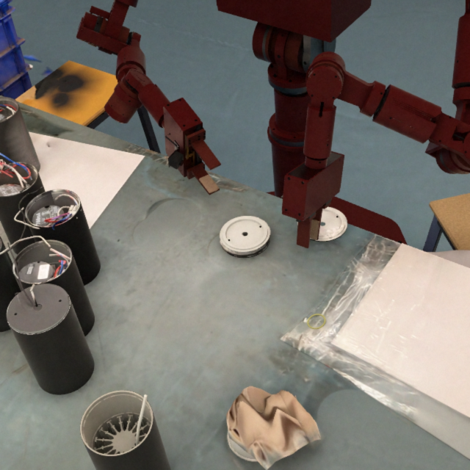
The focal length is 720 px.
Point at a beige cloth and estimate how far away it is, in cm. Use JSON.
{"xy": [268, 435], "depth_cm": 100.7}
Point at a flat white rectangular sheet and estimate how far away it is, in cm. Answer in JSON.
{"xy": [384, 345], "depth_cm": 116.2}
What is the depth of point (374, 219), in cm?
219.0
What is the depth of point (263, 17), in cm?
150.3
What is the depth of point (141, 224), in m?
1.42
